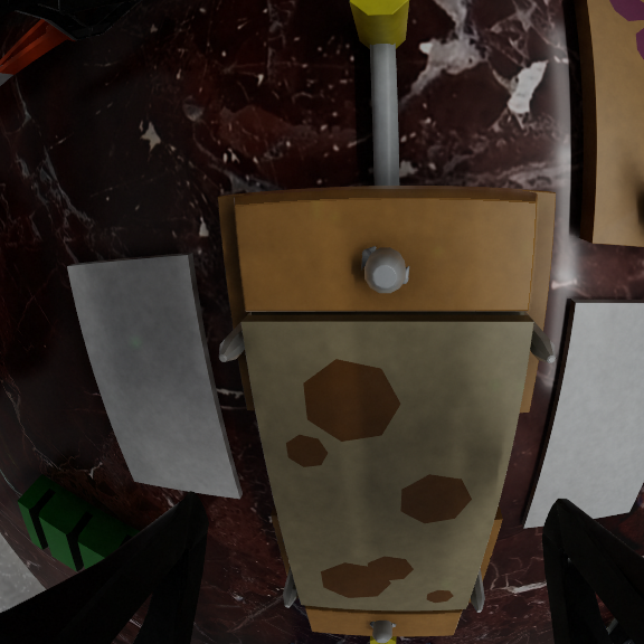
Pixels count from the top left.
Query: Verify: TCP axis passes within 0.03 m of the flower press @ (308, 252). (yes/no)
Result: no
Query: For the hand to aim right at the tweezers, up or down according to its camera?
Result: up
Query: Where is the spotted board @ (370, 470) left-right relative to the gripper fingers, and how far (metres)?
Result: 0.001 m left
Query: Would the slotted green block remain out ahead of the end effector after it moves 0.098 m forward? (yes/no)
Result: no
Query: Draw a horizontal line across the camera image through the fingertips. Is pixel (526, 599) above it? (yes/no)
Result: no
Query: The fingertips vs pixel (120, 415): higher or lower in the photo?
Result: lower
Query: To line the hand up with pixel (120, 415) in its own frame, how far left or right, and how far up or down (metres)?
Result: 0.142 m left and 0.041 m down
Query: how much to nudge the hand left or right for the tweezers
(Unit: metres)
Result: 0.149 m left
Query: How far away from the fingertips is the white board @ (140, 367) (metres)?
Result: around 0.149 m
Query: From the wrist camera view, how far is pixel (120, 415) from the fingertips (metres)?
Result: around 0.174 m
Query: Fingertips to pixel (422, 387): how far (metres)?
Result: around 0.040 m
